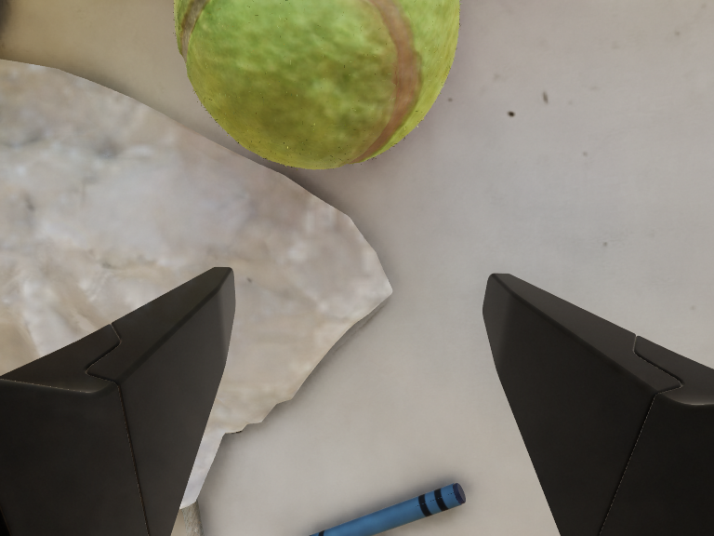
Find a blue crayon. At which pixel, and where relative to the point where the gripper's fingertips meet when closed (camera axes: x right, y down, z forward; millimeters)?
(404,511), offset (18, 87, 84)

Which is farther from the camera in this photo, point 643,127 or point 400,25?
point 643,127

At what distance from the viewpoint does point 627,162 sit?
0.162m

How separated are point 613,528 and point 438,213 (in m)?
0.116

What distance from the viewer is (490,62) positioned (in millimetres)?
161

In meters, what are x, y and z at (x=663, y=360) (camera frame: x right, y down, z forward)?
(0.042, 0.013, 0.073)

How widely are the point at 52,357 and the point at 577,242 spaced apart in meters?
0.154

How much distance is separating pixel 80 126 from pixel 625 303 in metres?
0.198

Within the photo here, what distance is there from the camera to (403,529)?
20.9 centimetres

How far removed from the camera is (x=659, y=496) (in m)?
0.064

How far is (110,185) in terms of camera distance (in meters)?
0.178

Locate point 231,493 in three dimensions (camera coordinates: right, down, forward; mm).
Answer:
(-55, 98, 220)

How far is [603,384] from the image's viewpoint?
74 mm

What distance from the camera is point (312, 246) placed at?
0.176 m

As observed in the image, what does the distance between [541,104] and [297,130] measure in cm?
9.3

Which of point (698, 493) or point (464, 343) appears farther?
point (464, 343)

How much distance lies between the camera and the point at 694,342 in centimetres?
17.2

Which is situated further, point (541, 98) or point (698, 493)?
point (541, 98)
